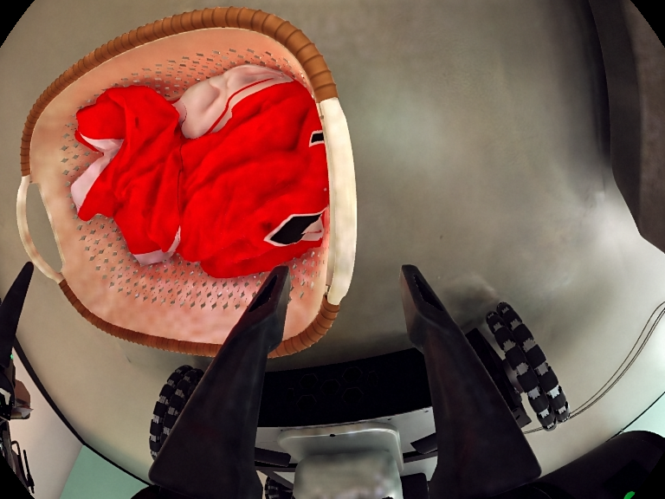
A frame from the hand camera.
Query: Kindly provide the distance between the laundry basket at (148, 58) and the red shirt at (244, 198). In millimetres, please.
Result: Around 135 mm.
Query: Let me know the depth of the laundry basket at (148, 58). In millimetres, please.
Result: 116 mm or so.
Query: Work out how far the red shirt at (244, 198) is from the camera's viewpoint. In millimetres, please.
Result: The red shirt at (244, 198) sits about 207 mm away.
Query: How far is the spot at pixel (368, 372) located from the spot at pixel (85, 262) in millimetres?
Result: 376 mm
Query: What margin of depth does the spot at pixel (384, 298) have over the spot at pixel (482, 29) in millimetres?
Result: It's 161 mm farther away.
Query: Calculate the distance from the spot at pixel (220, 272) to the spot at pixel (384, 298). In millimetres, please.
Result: 211 mm
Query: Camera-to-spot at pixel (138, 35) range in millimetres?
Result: 85 mm, roughly.
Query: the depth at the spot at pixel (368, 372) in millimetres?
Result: It's about 335 mm away.
